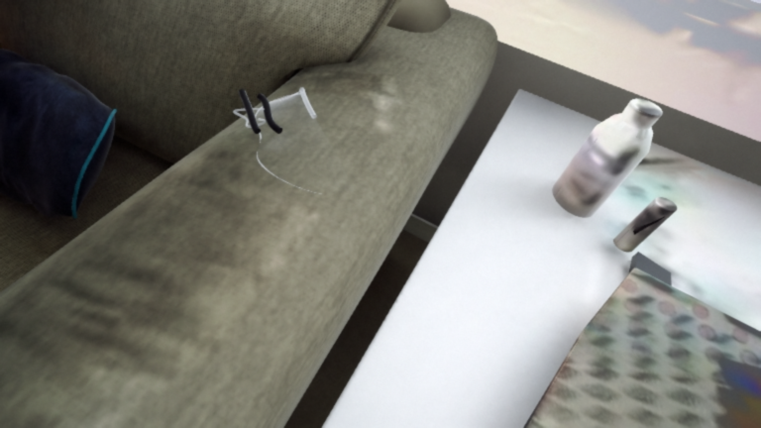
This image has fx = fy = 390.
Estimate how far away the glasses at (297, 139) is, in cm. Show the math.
True size ≈ 6.8 cm
Edges: (257, 160), (320, 128)
Size in the image = √((320 − 257)² + (160 − 128)²) = 71 px
Distance = focal length × true size ÷ size in the image = 390 × 6.8 ÷ 71 = 37.4 cm
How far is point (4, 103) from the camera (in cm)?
52.4
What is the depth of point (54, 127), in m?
0.475
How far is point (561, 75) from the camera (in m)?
0.797
